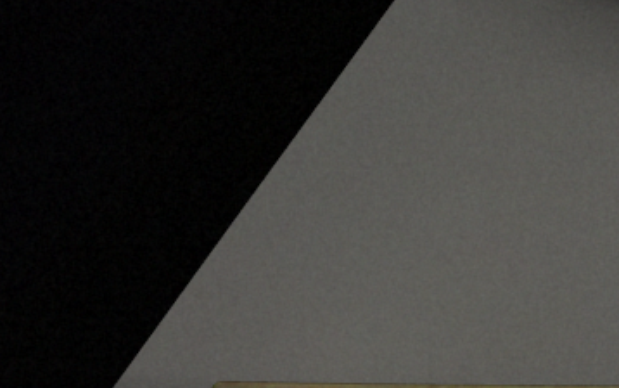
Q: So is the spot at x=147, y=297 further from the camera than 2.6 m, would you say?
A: no
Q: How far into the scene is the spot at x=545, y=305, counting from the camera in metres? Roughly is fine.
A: 0.33
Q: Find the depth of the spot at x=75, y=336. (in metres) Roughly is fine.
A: 1.11
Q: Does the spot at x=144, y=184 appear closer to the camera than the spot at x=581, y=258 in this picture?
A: no
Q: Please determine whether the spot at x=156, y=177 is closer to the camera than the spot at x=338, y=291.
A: no
